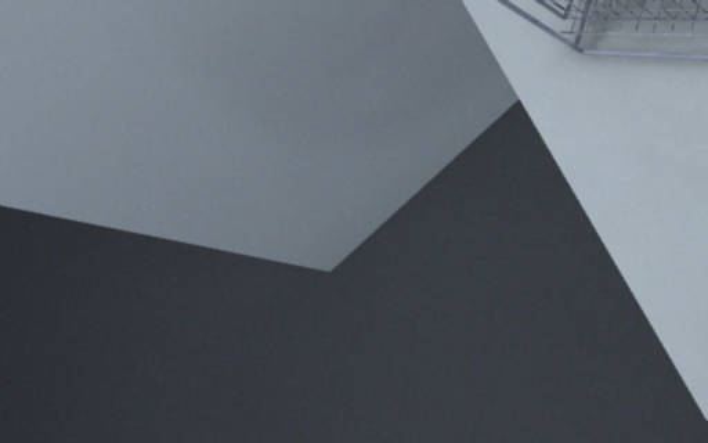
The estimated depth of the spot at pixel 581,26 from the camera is 56.9 centimetres.
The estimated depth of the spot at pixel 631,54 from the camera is 54.4 centimetres.
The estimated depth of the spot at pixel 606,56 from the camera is 56.1 centimetres.
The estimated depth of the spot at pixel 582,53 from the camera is 57.4 centimetres.
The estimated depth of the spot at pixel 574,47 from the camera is 56.8 centimetres.
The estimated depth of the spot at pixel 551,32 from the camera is 54.7 centimetres.
